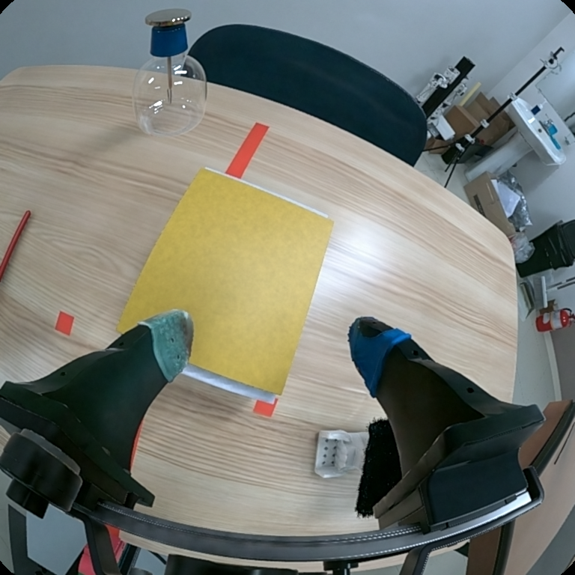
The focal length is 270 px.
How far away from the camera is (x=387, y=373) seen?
9.2 centimetres

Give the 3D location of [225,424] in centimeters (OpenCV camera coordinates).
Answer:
(-5.8, 12.7, 22.9)

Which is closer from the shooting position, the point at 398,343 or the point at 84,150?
the point at 398,343

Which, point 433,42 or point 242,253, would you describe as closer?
point 242,253

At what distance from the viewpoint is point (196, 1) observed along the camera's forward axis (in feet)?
1.564

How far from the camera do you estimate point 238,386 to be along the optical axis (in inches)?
6.63

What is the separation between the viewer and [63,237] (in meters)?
0.227

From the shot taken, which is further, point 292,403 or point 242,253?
point 292,403

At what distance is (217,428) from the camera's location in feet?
0.740

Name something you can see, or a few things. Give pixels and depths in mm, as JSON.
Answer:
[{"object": "slab", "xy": [235, 283], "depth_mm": 176}, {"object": "clear glass container", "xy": [180, 85], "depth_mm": 220}, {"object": "blue stopper", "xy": [170, 22], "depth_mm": 151}, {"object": "red rod", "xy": [28, 212], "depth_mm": 212}]

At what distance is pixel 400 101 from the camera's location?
0.363 meters

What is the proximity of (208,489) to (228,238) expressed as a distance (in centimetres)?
23.1

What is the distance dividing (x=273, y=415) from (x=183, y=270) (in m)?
0.162

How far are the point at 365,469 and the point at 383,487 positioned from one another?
0.089ft

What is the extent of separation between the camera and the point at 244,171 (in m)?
0.305

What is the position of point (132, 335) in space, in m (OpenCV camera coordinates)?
(-0.056, 0.017, 0.087)

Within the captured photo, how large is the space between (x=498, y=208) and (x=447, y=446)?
6.593 feet

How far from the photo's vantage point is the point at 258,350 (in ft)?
0.553
